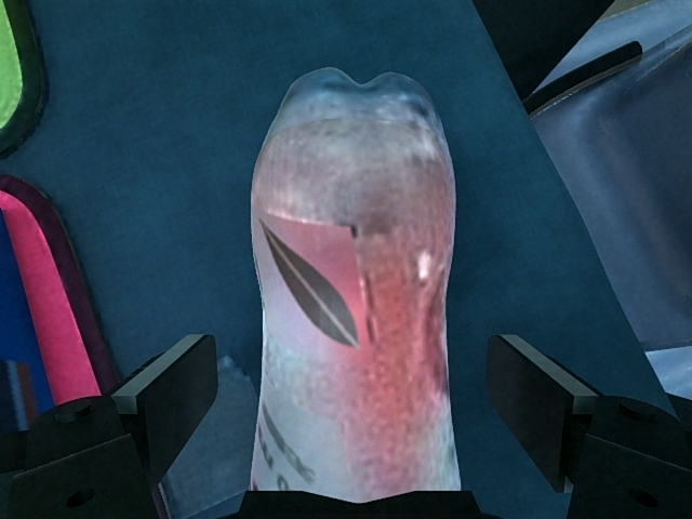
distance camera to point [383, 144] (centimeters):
8.3
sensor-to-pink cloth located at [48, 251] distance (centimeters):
14.4
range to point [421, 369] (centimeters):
8.4
